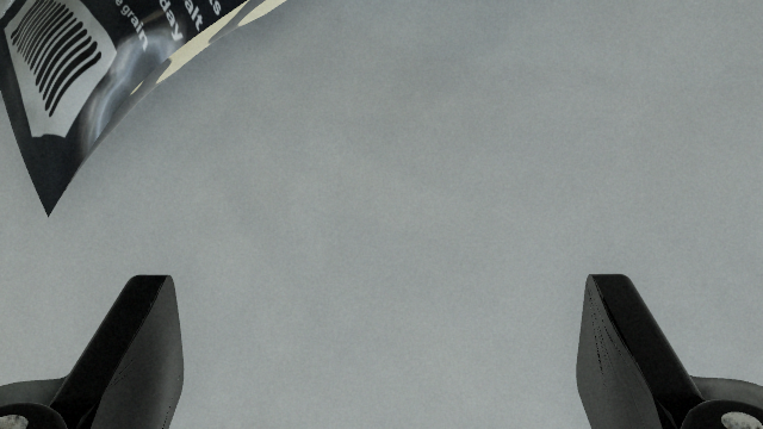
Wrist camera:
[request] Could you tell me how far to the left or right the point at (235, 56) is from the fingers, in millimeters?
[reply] left 36 millimeters
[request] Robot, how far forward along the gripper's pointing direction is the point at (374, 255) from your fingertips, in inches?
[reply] 2.3 inches
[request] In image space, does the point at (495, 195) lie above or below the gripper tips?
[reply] above
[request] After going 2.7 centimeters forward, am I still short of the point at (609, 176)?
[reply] yes
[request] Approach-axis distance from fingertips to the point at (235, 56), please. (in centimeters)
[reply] 7.8 centimeters
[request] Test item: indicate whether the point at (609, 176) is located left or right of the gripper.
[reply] right
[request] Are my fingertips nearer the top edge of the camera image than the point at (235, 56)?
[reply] no
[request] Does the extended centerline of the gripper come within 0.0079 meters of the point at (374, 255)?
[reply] no
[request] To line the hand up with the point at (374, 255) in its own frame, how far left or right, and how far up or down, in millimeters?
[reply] left 1 millimeter; down 18 millimeters
